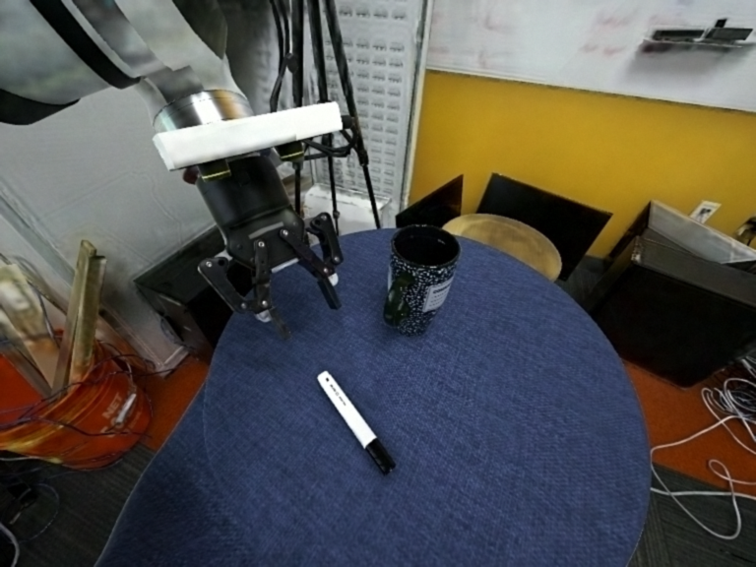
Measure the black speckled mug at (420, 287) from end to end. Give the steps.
Physical span ~ 16.5 cm
Endpoints: (414, 336), (428, 225)
Apparent span = sqrt((428 - 414)**2 + (336 - 225)**2) = 112 px
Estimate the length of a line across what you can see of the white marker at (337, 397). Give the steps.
Physical span ~ 10.4 cm
Endpoints: (321, 373), (369, 441)
Apparent span = sqrt((369 - 321)**2 + (441 - 373)**2) = 83 px
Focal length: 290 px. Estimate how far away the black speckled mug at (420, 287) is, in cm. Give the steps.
Depth = focal length * physical span / apparent span = 290 * 16.5 / 112 = 42.7 cm
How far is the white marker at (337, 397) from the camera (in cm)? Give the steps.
Depth = focal length * physical span / apparent span = 290 * 10.4 / 83 = 36.3 cm
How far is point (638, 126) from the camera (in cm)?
121.5
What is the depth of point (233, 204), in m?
0.26
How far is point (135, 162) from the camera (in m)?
0.81
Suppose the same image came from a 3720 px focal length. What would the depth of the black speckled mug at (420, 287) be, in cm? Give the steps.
Depth = focal length * physical span / apparent span = 3720 * 16.5 / 112 = 548.0 cm
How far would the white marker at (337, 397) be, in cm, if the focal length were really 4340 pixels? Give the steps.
Depth = focal length * physical span / apparent span = 4340 * 10.4 / 83 = 543.8 cm
